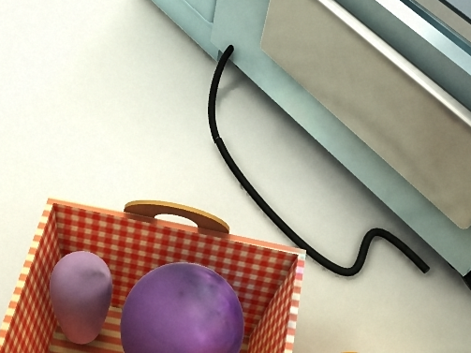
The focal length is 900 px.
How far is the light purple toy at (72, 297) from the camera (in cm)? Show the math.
Actual span ≈ 4.2 cm
Opposite edges: (50, 297), (111, 297)
Span in the image = 111 - 50 = 61 px
Distance = focal length · actual span / span in the image = 900 · 4.2 / 61 = 62.0 cm
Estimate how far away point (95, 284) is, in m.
0.615
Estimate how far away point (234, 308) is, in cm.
59.0
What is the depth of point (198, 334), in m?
0.569
